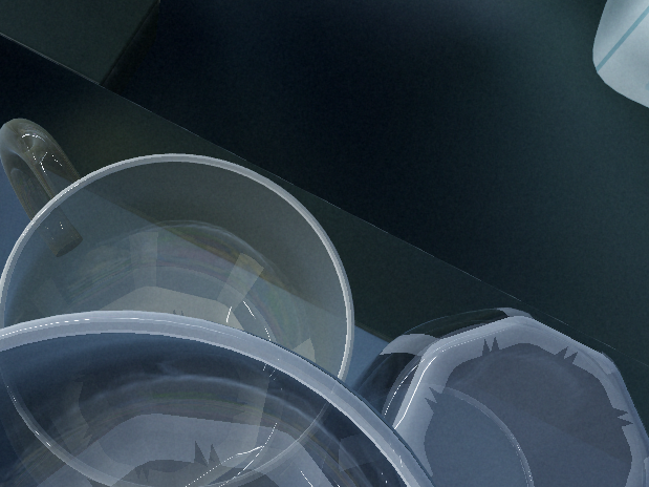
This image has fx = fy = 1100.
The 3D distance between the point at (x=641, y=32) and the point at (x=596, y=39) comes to 4.0 cm.
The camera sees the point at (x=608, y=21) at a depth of 44.7 cm.
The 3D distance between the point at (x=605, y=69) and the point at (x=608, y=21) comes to 2.0 cm.
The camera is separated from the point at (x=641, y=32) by 41.9 cm.
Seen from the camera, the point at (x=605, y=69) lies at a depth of 44.9 cm.
